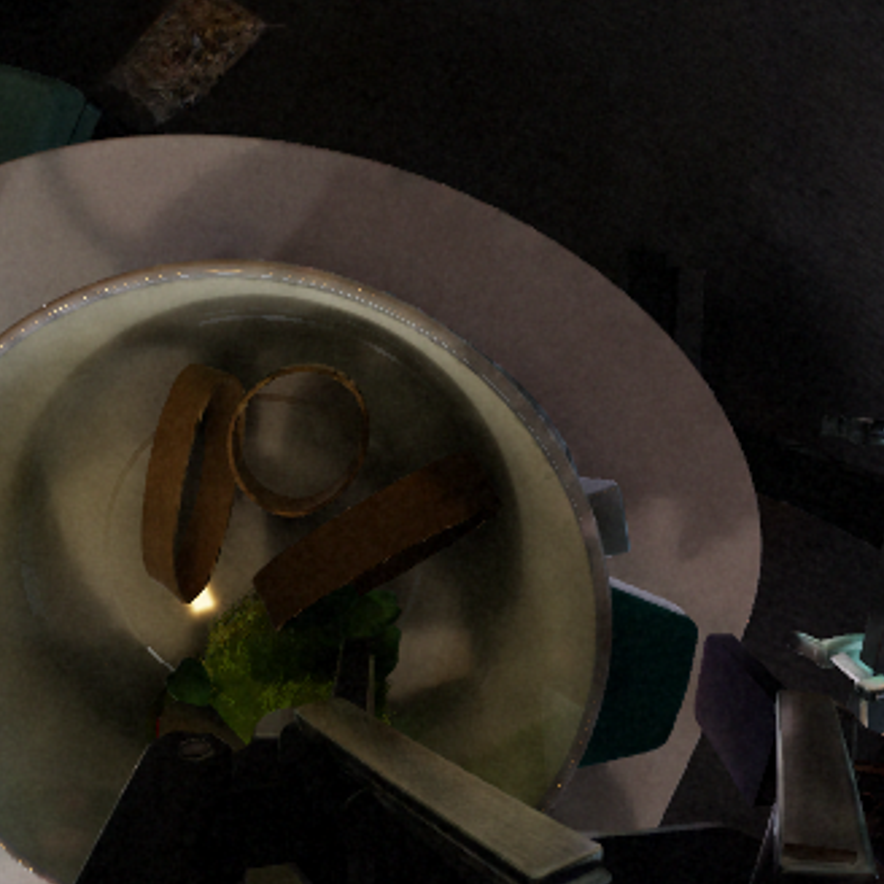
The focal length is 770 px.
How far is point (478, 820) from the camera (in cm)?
8.0
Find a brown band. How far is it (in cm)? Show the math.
Pixel: (408, 518)
Endpoints: (264, 606), (487, 475)
Size in pixels = sqrt((487 - 264)^2 + (606 - 475)^2) = 259 px
Actual size ≈ 5.3 cm
Depth = focal length * actual size / size in pixels = 770 * 5.3 / 259 = 15.8 cm
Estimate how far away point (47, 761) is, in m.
0.149
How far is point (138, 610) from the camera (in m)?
0.173
